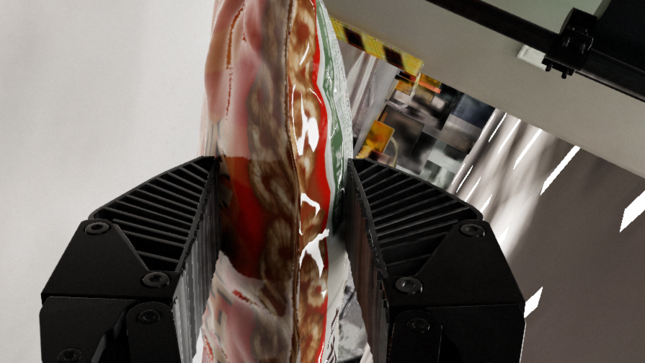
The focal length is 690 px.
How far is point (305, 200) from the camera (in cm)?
15.4
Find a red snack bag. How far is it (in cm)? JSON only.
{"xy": [297, 72], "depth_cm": 14.6}
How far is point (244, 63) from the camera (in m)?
0.162
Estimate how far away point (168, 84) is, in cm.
52.0
